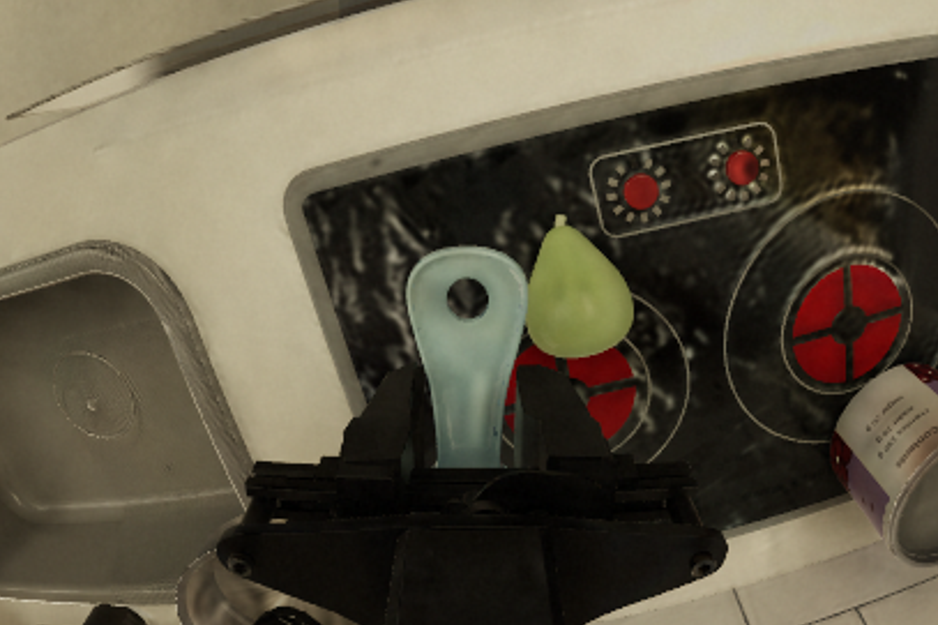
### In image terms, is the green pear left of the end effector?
no

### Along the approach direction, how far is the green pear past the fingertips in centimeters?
2.2

